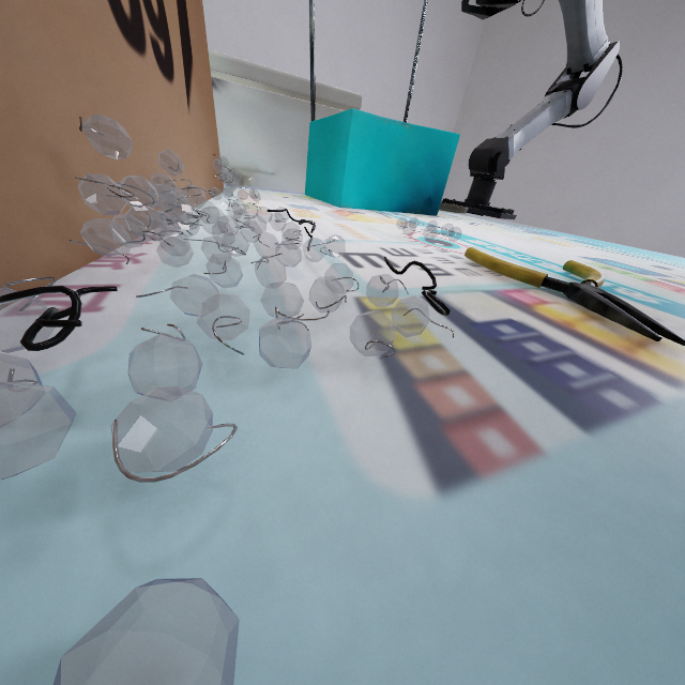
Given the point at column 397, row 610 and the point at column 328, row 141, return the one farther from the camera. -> The point at column 328, row 141
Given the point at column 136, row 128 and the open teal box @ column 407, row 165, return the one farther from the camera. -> The open teal box @ column 407, row 165
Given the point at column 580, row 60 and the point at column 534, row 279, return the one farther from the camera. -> The point at column 580, row 60
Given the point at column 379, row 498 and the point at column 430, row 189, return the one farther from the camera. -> The point at column 430, row 189
